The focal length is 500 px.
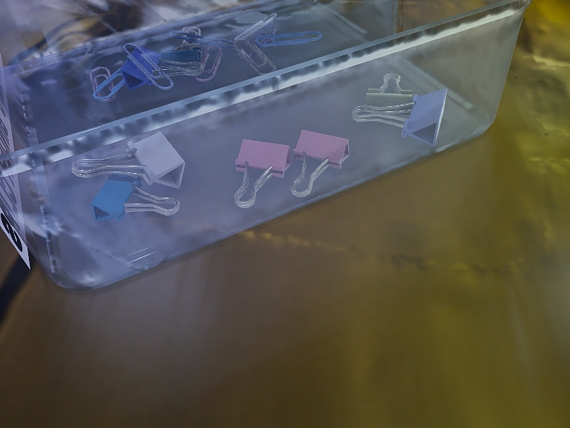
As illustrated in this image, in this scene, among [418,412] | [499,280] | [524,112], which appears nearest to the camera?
[418,412]

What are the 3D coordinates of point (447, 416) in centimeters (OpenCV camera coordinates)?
(3.2, 4.0, 9.8)

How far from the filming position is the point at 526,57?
0.629ft

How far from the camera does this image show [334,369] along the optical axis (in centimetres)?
10.7

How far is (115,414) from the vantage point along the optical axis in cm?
10.4

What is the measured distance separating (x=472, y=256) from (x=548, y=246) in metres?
0.02

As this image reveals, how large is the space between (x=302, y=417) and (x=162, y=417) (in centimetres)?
2.9

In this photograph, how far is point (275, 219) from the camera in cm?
14.1

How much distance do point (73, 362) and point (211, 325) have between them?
32 mm

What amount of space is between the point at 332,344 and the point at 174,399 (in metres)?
0.04

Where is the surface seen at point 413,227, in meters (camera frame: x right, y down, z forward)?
(0.035, 0.004, 0.134)

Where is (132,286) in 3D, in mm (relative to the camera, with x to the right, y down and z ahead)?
(-39, 19, 128)

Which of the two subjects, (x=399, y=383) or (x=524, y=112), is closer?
(x=399, y=383)

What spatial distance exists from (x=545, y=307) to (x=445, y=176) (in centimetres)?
4.9

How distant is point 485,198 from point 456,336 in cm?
4.7

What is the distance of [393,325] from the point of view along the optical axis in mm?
113

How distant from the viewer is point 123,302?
0.12 metres

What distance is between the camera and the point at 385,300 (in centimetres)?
11.9

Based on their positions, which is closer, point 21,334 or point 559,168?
point 21,334

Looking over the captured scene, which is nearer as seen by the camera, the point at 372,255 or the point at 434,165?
the point at 372,255

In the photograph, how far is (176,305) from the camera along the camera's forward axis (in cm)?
12.2

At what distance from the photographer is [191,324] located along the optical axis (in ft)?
0.39

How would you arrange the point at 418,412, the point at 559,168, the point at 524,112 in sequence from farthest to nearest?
the point at 524,112 → the point at 559,168 → the point at 418,412
